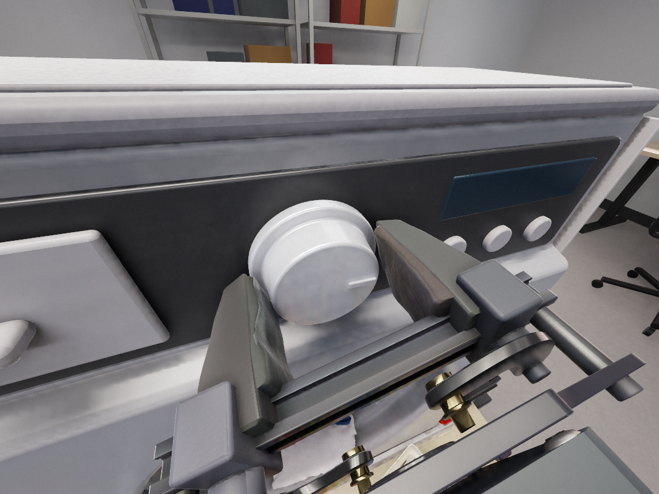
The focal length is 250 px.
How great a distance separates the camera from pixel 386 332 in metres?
0.129

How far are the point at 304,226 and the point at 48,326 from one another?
81 millimetres

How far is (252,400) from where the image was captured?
0.164 feet

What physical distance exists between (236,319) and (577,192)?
7.42 inches

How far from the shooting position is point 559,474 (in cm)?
2.0

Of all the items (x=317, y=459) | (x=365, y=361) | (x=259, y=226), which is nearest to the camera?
(x=365, y=361)

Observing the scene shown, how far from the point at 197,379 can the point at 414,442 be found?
385 millimetres

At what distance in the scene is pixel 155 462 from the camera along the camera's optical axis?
0.419ft

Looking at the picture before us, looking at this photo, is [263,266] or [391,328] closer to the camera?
[263,266]

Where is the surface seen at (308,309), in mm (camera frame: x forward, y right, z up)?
(88, -7, -22)

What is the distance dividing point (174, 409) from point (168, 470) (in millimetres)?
63

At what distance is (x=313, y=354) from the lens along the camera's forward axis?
0.385ft

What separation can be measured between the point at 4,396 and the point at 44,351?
40 mm

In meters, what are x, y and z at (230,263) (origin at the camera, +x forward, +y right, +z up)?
(0.089, -0.035, -0.006)

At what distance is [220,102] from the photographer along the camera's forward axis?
62mm

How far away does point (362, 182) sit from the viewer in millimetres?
87

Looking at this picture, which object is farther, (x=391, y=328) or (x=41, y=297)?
(x=391, y=328)

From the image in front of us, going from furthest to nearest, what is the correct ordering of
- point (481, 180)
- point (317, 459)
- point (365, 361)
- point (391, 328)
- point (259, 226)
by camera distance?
1. point (317, 459)
2. point (391, 328)
3. point (481, 180)
4. point (259, 226)
5. point (365, 361)

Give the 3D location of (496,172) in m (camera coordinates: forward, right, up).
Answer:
(0.105, 0.072, 0.032)

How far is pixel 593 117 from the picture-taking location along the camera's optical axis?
0.369 feet

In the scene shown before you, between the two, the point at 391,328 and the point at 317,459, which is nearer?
the point at 391,328

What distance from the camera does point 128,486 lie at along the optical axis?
0.441 ft

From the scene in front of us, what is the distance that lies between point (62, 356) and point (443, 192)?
0.486 ft
